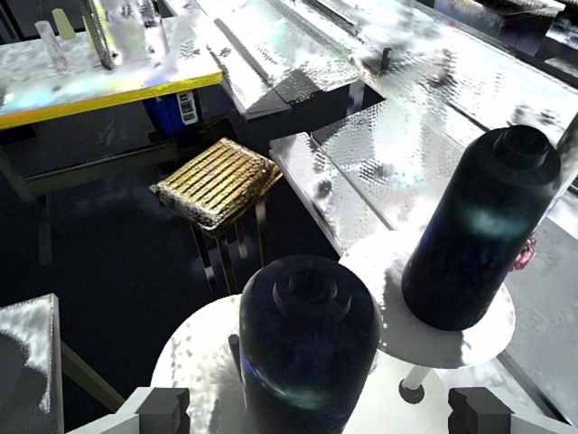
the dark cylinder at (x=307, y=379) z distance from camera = 11.7 centimetres.
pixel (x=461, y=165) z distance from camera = 19.1 centimetres.
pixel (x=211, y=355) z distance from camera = 24.9 centimetres.
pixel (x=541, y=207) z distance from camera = 17.6 centimetres.
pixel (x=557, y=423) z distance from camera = 8.9 centimetres.
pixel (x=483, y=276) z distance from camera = 21.2 centimetres.
